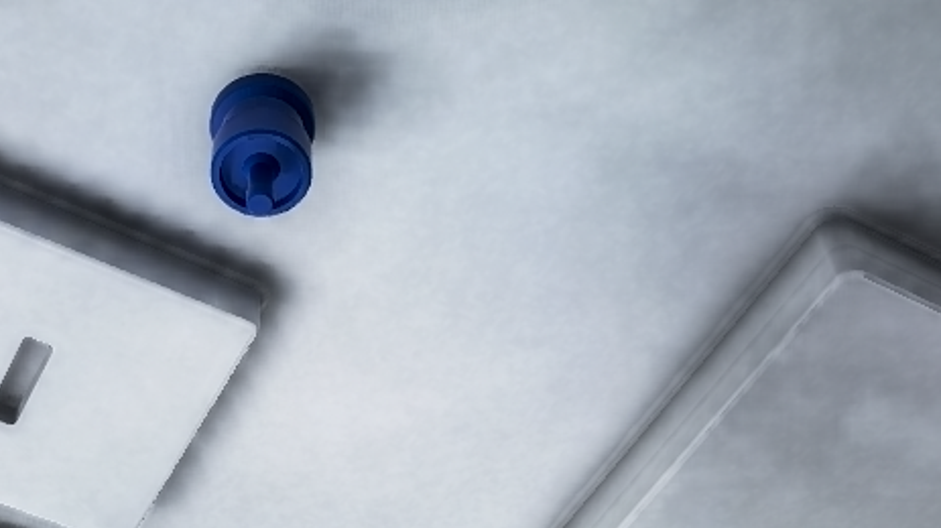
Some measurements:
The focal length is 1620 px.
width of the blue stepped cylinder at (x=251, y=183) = 1.3 cm
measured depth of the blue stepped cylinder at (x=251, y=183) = 20.4 cm
